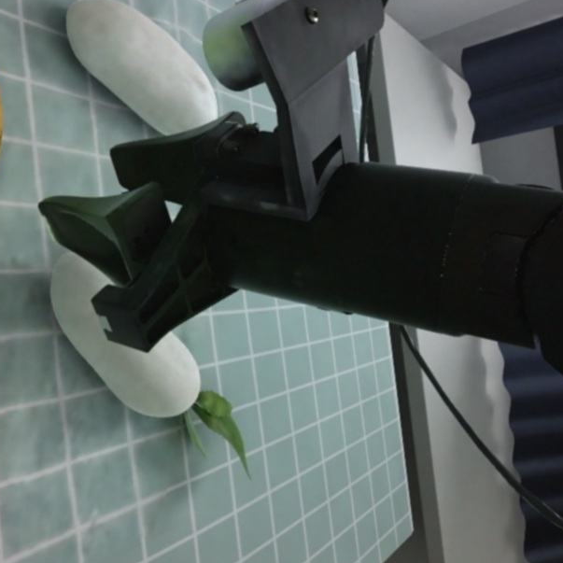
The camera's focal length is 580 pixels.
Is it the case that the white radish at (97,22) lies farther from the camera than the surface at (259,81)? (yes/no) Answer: Yes.
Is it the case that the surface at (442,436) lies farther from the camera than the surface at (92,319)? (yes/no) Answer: Yes.
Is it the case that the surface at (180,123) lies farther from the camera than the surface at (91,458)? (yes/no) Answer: Yes.
